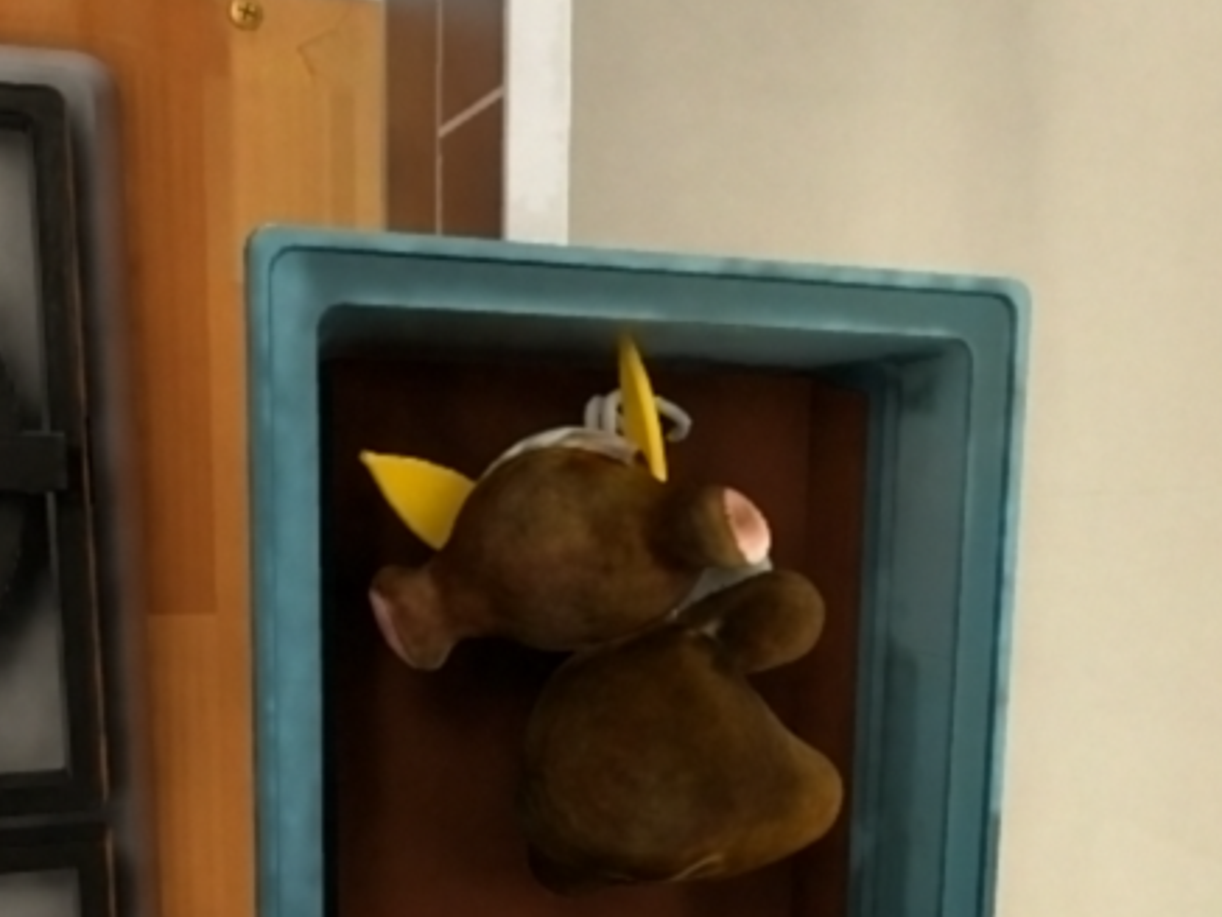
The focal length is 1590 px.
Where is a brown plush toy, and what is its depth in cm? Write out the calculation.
Location: (717, 773)
Edge pixels: (502, 456), (758, 866)
Span in pixels = √((758 - 502)² + (866 - 456)²) = 483 px
True span ≈ 6.2 cm
Distance from the camera = focal length × true span / span in pixels = 1590 × 6.2 / 483 = 20.4 cm
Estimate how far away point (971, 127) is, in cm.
102.4
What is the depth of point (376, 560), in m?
0.22
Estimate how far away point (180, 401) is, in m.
0.33
